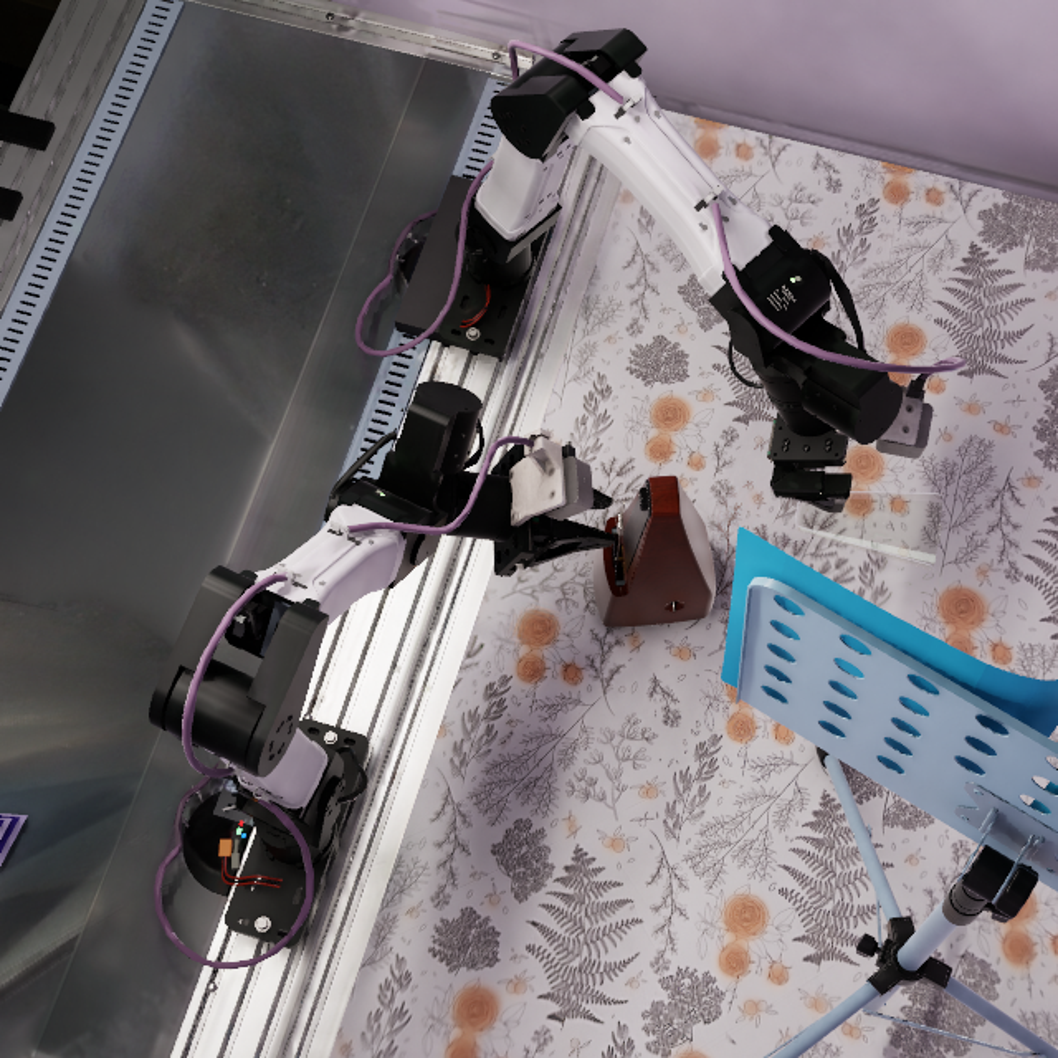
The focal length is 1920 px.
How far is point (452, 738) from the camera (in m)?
1.778
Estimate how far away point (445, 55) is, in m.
2.077
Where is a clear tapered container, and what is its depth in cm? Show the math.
Position in the image: (906, 528)
Edges: (795, 523), (942, 531)
Span in the image = √((942 − 795)² + (531 − 523)²) = 147 px
Real span ≈ 13.9 cm
Distance from the camera = focal length × real span / span in the image = 1920 × 13.9 / 147 = 181.6 cm
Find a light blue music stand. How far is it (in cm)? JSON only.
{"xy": [951, 711], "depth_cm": 107.6}
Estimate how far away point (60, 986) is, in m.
1.694
